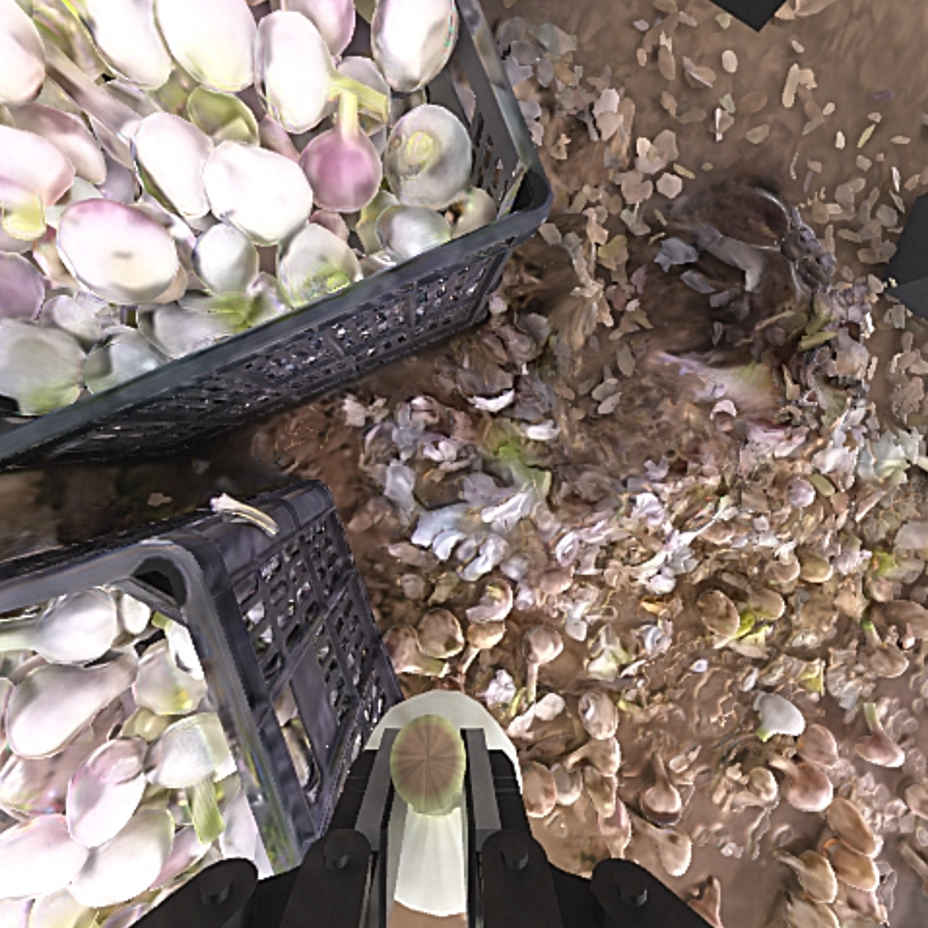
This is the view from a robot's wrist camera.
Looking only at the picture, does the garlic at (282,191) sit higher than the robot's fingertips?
Yes.

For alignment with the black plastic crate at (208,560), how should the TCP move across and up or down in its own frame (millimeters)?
117 millimetres to the left, 44 millimetres up.

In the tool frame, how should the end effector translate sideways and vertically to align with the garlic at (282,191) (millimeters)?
100 millimetres to the left, 266 millimetres up.

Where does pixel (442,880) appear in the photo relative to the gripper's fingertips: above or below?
Below.

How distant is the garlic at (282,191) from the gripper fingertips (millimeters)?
Approx. 306 millimetres.

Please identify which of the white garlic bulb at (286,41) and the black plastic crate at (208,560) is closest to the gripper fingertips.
The black plastic crate.

